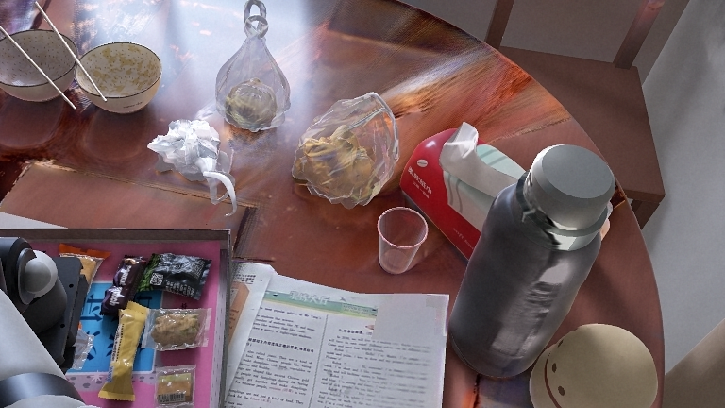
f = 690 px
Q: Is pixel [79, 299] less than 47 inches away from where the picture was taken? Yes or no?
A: Yes
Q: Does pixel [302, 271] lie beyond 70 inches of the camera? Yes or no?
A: No
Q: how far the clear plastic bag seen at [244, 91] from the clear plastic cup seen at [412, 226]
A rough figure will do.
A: Approx. 12 inches
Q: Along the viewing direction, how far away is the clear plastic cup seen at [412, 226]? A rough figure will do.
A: Approx. 34 inches
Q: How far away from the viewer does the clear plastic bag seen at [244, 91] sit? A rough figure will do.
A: Approx. 37 inches
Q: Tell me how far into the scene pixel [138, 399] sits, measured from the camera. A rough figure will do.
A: Approx. 29 inches
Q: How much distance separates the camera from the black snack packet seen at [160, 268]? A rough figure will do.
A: Approx. 32 inches
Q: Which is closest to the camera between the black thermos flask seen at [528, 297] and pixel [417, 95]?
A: The black thermos flask seen at [528, 297]
